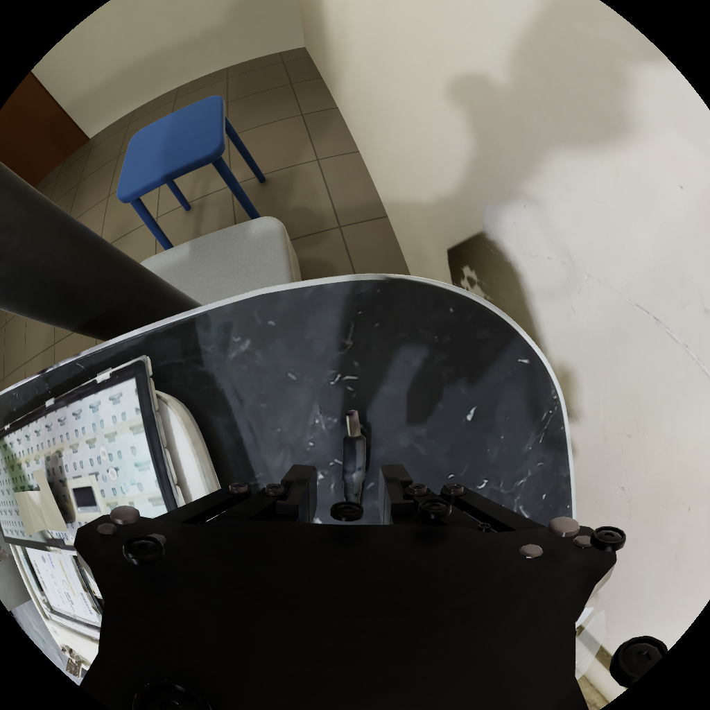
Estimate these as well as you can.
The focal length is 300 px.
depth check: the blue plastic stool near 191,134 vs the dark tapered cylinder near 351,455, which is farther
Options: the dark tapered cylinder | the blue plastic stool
the blue plastic stool
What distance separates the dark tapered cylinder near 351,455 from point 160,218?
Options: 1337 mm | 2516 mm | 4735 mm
1337 mm
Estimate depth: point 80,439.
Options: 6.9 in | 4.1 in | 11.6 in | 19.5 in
4.1 in
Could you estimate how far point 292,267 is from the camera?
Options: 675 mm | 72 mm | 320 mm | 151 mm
675 mm
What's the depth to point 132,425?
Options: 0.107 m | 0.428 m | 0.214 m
0.107 m
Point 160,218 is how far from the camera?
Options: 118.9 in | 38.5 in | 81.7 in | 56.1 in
38.5 in
